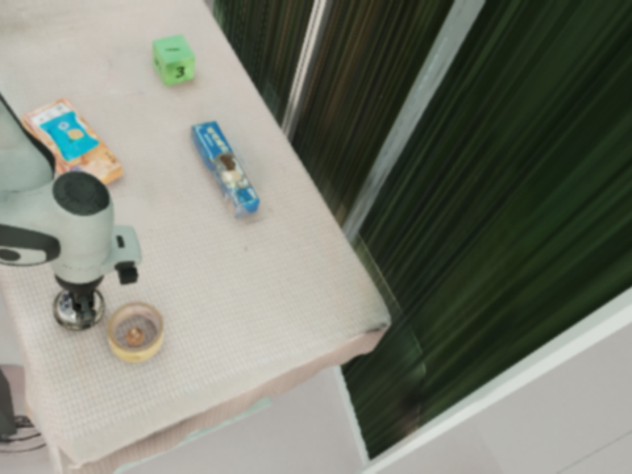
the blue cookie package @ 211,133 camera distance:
1295 millimetres
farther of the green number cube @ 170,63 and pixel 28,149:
the green number cube @ 170,63
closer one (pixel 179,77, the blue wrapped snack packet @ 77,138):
the blue wrapped snack packet @ 77,138
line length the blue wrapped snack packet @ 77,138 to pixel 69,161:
46 millimetres
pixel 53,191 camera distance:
787 millimetres
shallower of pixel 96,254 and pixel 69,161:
pixel 96,254
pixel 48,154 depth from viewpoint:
873 millimetres
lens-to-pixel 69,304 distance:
1043 millimetres
